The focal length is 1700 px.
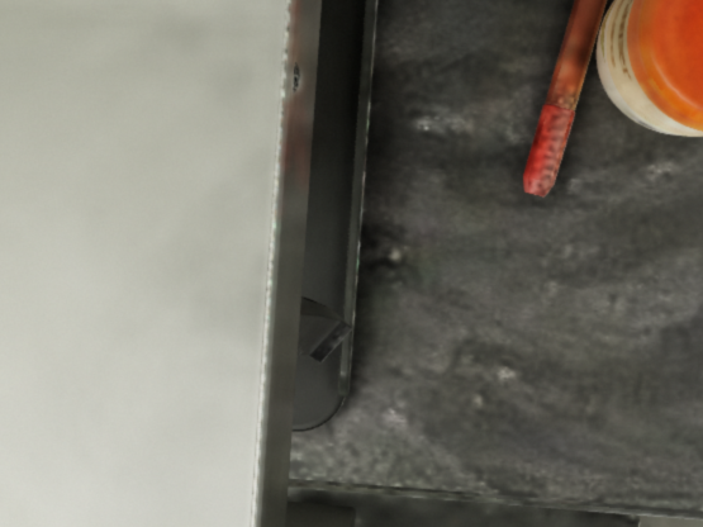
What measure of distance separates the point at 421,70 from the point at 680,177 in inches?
5.12

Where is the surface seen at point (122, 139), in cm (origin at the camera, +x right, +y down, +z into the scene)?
(-4.7, -2.5, 34.9)

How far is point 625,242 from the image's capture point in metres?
0.792

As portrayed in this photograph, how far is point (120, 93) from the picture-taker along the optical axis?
1.143ft

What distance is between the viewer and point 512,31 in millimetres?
788

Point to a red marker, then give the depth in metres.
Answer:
(578,23), 0.772 metres

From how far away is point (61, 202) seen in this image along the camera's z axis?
35.0 cm

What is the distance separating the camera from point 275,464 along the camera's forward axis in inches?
15.98

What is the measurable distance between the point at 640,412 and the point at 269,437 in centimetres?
44.7

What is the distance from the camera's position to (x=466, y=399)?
801mm

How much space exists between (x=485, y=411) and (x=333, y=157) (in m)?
0.139

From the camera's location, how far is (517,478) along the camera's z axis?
2.632ft

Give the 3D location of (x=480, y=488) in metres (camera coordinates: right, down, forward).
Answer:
(0.061, 0.107, 0.803)

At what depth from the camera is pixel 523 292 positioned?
0.796 meters

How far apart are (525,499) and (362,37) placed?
0.230 m
